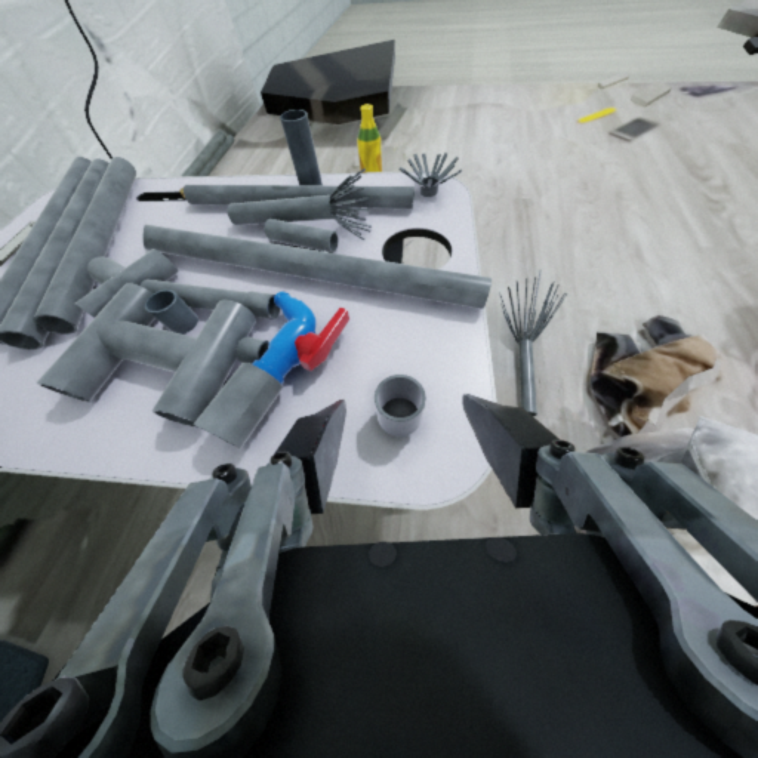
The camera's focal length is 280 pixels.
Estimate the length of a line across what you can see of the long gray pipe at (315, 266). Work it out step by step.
Physical span ≈ 2.6 cm
Endpoints: (313, 279), (318, 251)
Span in the image = √((318 - 313)² + (279 - 251)²) = 28 px
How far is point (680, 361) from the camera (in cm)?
41.2
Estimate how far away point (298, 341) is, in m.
0.210
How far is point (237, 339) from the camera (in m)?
0.225
